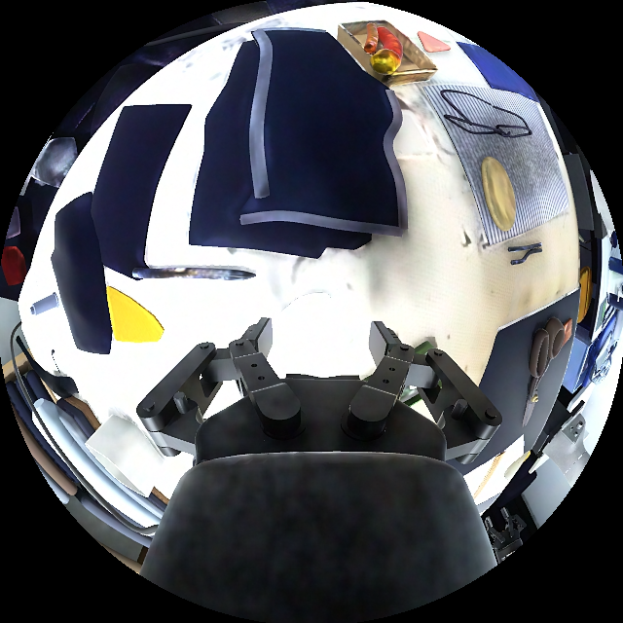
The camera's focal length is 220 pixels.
Work out where to send the fingers, relative to themselves, to reach the dark flat sheet seen at (124, 235). In cm, please.
21 cm left, 9 cm up, 3 cm forward.
Fingertips to the brown scissors seen at (550, 345), what's the distance in cm?
33 cm.
How far do I need to slide sideways to line up with the dark pen seen at (166, 272) in cm?
14 cm left.
how far the surface at (146, 454) from gripper fingers
In cm, please.
43 cm.
Where is the surface at (369, 125) left-right relative to the gripper fingers, and how far in cm?
4 cm right.
I want to know how far the dark pen seen at (166, 272) is from the camera. In cm, please.
16 cm.
To aim straight at the dark pen seen at (166, 272), how far up or down in the gripper's frame should the gripper travel in cm?
4 cm up.
Figure out the three-component gripper-frame offset to the surface at (284, 165). In cm, please.
3 cm left, 12 cm up, 2 cm forward.
